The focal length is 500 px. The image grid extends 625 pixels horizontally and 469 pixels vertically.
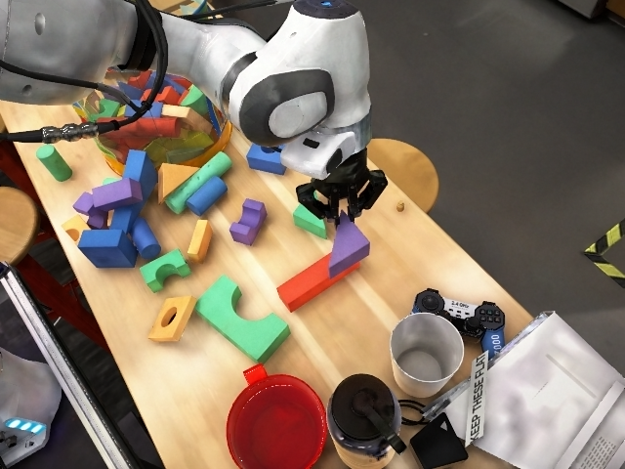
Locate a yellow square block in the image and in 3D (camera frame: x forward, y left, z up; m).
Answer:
[187, 307], at (0.816, 0.203, -0.118)

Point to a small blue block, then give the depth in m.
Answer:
[141, 237], 0.917 m

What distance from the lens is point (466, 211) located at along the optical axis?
2147 millimetres

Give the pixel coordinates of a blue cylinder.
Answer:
[199,207]

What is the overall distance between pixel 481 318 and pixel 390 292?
0.156 m

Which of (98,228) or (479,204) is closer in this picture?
(98,228)

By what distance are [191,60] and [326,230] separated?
445 mm

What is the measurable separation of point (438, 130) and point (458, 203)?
42.7 cm

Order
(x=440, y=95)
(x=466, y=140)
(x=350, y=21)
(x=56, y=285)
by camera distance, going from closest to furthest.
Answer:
(x=350, y=21) < (x=56, y=285) < (x=466, y=140) < (x=440, y=95)

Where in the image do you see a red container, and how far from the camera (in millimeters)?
(283, 408), 722 millimeters

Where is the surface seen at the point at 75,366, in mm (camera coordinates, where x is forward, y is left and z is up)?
(878, 414, -231)

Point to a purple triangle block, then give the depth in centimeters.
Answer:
[348, 254], 73.8 centimeters

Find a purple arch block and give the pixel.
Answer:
(254,224)

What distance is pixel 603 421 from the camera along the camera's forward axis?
2.157 feet

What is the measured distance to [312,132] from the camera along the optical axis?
2.005ft

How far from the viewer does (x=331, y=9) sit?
51.2 cm

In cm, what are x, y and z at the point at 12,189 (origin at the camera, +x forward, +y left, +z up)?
(148.6, 89.0, 13.5)

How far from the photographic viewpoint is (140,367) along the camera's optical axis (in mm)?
825

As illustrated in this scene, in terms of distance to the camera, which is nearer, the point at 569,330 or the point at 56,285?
the point at 569,330

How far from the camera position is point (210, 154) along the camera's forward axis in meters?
1.037

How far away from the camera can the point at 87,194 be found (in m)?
0.934

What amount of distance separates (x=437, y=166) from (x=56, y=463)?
1.904m

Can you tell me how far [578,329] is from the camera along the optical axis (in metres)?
1.843
